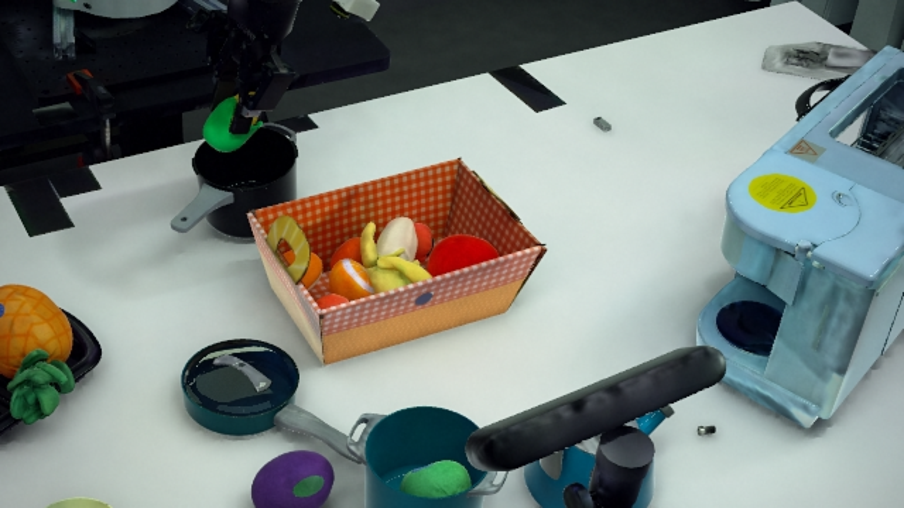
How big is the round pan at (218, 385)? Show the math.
Real size ≈ 11.1 cm
Edge pixels: (183, 378), (299, 378)
Apparent size = 299 - 183 = 116 px
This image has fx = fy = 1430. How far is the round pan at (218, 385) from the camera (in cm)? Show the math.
Distance from the camera = focal length × real size / apparent size = 1430 × 11.1 / 116 = 136.8 cm
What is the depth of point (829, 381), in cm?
139.2
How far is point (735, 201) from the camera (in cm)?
139.3
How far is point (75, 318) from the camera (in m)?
1.443
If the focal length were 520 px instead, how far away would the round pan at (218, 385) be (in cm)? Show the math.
Distance from the camera = focal length × real size / apparent size = 520 × 11.1 / 116 = 49.8 cm
